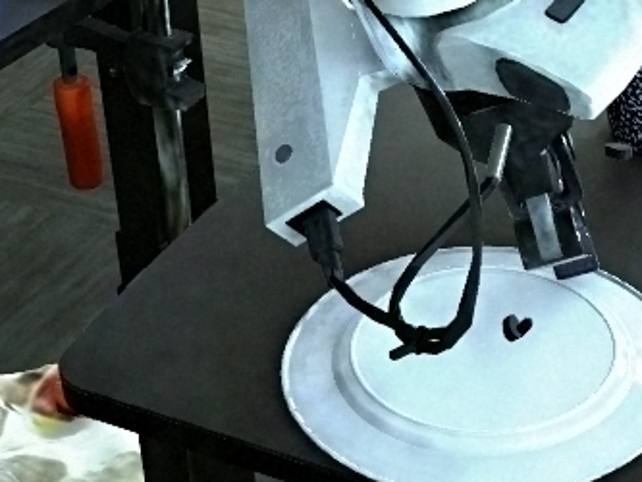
Operator: The spot at pixel (x=0, y=321) vs the spot at pixel (x=405, y=448): is the first one nearer the camera?
A. Yes
B. No
Robot: B. No
Operator: How far is the spot at pixel (x=133, y=355) from where the picture was taken?
A. 3419mm
B. 882mm
C. 1737mm
Robot: B. 882mm
Operator: How far does the camera sit from the spot at pixel (x=425, y=47)?
A. 6216mm
B. 719mm
C. 3028mm
D. 1475mm
Robot: B. 719mm
Operator: Work out how far the spot at pixel (x=336, y=455) is from the camera's viewpoint.
A. 1621mm
B. 3253mm
C. 807mm
Robot: C. 807mm
Operator: Need depth of the spot at pixel (x=581, y=80) from the camera.
A. 689mm
B. 2911mm
C. 1416mm
Robot: A. 689mm
Operator: Find the distance between the spot at pixel (x=336, y=455) and the spot at pixel (x=133, y=355).
A. 44mm
B. 90mm
C. 128mm
D. 63mm
Robot: C. 128mm
